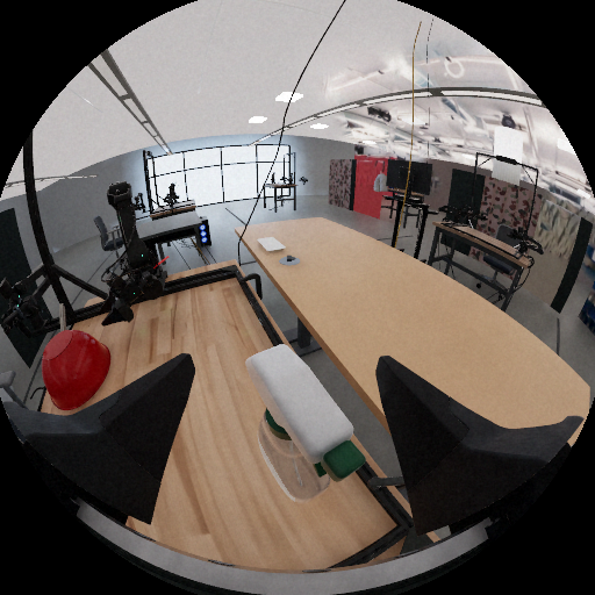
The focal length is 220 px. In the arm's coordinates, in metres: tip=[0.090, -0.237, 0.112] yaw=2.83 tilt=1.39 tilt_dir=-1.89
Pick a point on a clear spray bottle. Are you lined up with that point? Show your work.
Clear spray bottle: pixel (298, 460)
Going straight down, the gripper lands at: (284, 393)
Error right in the image ≈ 0.007 m
Error up in the image ≈ -0.006 m
Image right, in the arm's axes = (cos(yaw), sin(yaw)) = (cos(2.83), sin(2.83)) = (-0.952, 0.307)
Image up, in the arm's axes = (-sin(yaw), cos(yaw)) = (-0.307, -0.952)
Move = error right × image right + error up × image up = 0.007 × (-0.952, 0.307) + (-0.006) × (-0.307, -0.952) = (-0.005, 0.008) m
Goal = tip + move = (0.090, -0.237) + (-0.005, 0.008) = (0.085, -0.229) m
Distance to move = √((-0.005)² + 0.008²) = 0.009 m
Lined up (within 0.02 m)? 0.009 < 0.02, so yes
